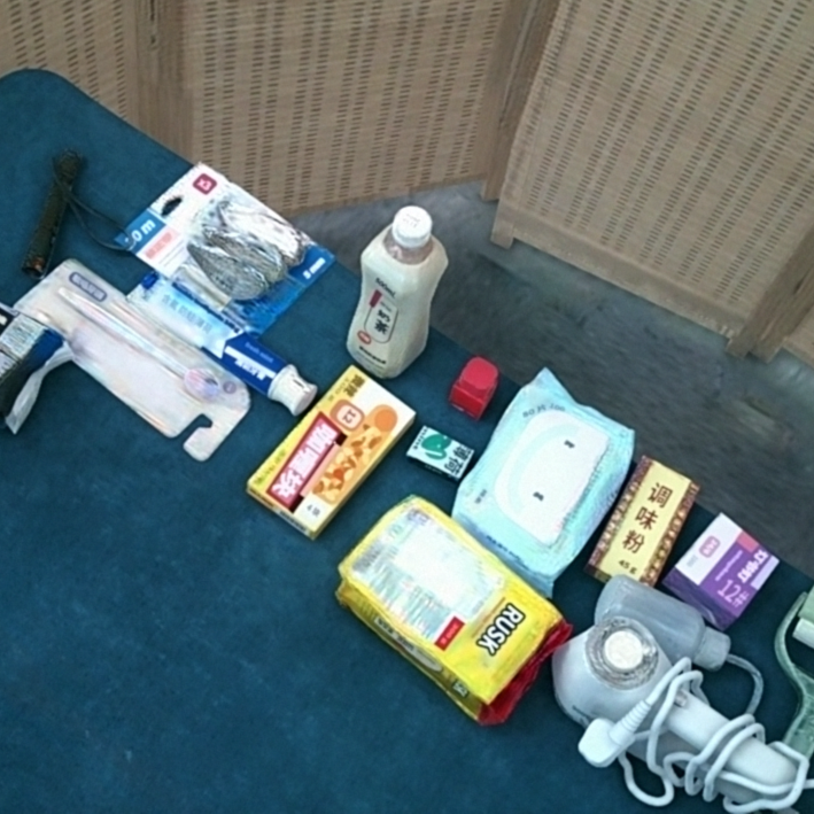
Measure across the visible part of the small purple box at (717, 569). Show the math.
Real span: about 6.5 cm
Opposite edges: (691, 547), (752, 598)
Span in the image = sqrt((752 - 691)^2 + (598 - 547)^2) = 80 px
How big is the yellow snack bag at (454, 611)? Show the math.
Real span: about 17.9 cm
Opposite edges: (365, 535), (533, 679)
Span in the image = sqrt((533 - 365)^2 + (679 - 535)^2) = 221 px
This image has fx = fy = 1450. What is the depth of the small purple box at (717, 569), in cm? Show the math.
Depth = focal length * real span / span in the image = 1450 * 6.5 / 80 = 117.8 cm
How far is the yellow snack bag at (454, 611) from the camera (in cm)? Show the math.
Depth = focal length * real span / span in the image = 1450 * 17.9 / 221 = 117.4 cm
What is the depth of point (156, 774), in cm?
117.8
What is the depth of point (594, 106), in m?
1.97
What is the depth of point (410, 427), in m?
1.33
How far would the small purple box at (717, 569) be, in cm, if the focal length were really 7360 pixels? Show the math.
Depth = focal length * real span / span in the image = 7360 * 6.5 / 80 = 598.0 cm
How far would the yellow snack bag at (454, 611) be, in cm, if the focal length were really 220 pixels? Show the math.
Depth = focal length * real span / span in the image = 220 * 17.9 / 221 = 17.8 cm
